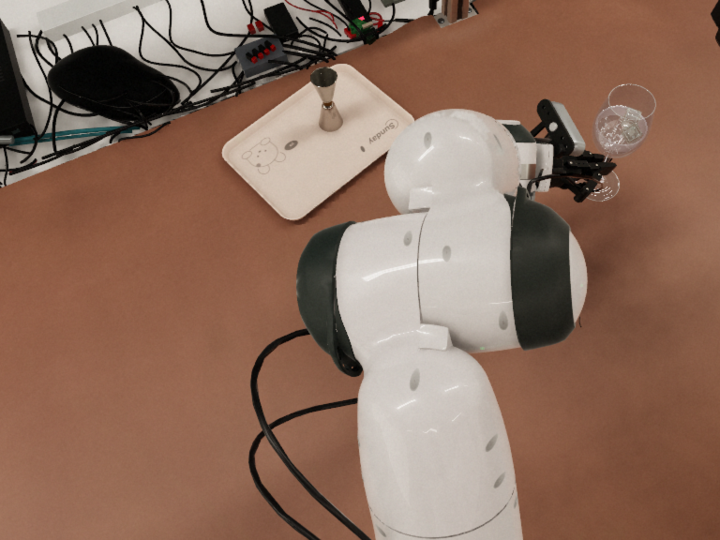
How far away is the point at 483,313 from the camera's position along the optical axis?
1.591ft

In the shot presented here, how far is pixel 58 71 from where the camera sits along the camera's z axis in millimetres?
1383

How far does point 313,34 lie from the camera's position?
4.655 feet

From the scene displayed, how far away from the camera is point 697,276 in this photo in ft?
3.684

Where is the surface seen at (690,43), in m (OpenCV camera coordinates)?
(0.624, -0.427, 1.334)

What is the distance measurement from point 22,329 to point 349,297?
2.831ft

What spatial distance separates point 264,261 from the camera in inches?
47.05

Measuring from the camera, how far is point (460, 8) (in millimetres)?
1374

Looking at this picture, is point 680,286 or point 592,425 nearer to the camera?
point 592,425

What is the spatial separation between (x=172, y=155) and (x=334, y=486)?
671 millimetres

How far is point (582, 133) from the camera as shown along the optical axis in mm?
1261

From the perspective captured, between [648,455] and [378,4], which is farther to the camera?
[378,4]

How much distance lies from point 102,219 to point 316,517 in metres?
0.641

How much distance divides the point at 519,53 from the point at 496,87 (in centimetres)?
9.5

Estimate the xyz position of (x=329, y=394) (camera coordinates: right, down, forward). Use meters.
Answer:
(-0.046, 0.190, 1.083)

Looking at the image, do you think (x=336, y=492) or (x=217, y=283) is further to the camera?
(x=217, y=283)

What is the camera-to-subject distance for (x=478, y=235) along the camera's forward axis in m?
0.492
